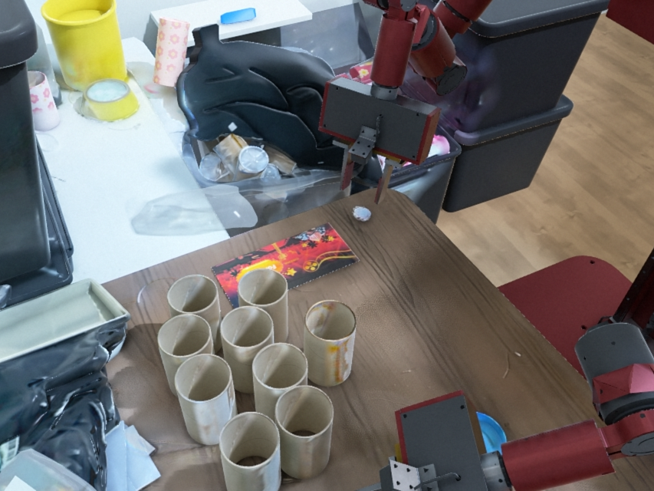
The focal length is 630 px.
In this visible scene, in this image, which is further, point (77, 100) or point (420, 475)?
point (77, 100)

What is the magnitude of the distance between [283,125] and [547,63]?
0.907 m

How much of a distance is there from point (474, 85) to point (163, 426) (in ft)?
4.319

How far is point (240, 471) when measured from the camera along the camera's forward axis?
619 mm

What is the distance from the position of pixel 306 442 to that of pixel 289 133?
0.762 m

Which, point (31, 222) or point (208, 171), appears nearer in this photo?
point (31, 222)

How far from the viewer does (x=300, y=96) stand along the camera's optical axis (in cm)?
132.6

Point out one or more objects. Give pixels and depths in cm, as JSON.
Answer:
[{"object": "cardboard tube", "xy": [233, 443], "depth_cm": 68.1}, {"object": "clear bag", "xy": [188, 206], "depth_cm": 104.7}]

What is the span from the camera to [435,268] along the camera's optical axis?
3.073 feet

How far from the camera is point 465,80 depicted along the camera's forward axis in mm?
1743

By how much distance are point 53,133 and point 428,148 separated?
75.4cm

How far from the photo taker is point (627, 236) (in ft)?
6.805

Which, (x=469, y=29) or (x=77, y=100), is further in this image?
(x=469, y=29)

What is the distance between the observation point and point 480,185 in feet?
6.794

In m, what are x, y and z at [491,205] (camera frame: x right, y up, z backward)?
(0.557, 0.136, -2.156)

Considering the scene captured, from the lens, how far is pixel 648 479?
0.726m

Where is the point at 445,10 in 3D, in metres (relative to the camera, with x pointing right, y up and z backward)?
(0.196, 0.388, -1.049)

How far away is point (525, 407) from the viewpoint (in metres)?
0.782
